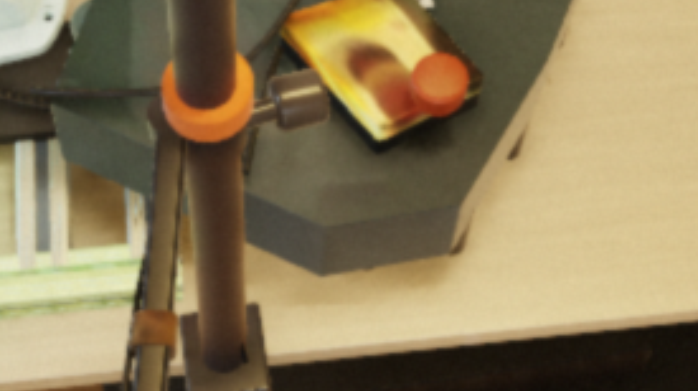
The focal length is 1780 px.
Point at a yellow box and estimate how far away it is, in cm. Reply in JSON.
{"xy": [399, 67], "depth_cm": 124.3}
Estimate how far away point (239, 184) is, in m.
1.047
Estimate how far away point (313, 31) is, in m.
1.247
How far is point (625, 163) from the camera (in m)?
1.446
